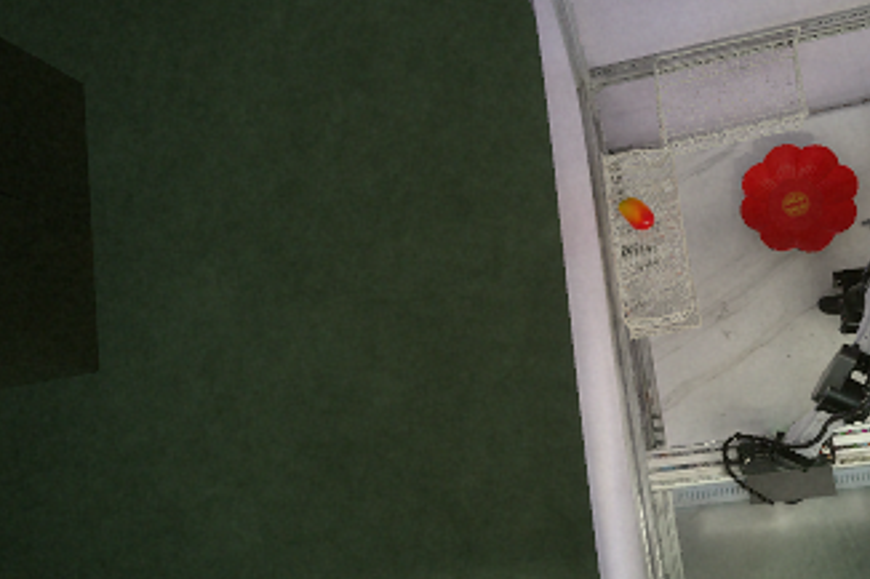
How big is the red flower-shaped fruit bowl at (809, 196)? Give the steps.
Physical size ~ 23.0 cm
Edge pixels: (744, 193), (853, 201)
Apparent size = sqrt((853 - 744)**2 + (201 - 193)**2) = 109 px
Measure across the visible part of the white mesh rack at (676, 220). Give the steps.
Physical size ~ 14.1 cm
Edge pixels: (611, 247), (685, 235)
Apparent size = sqrt((685 - 611)**2 + (247 - 235)**2) = 75 px
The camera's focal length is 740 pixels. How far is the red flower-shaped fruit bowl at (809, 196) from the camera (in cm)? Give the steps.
Depth = focal length * physical size / apparent size = 740 * 23.0 / 109 = 156.1 cm
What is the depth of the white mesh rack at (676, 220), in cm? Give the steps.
Depth = focal length * physical size / apparent size = 740 * 14.1 / 75 = 139.1 cm
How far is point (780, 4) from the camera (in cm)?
127.7
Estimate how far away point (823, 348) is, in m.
1.637
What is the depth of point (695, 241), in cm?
172.1
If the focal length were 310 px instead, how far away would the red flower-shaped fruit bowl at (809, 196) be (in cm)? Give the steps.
Depth = focal length * physical size / apparent size = 310 * 23.0 / 109 = 65.4 cm
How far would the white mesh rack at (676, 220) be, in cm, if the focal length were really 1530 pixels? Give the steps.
Depth = focal length * physical size / apparent size = 1530 * 14.1 / 75 = 287.6 cm
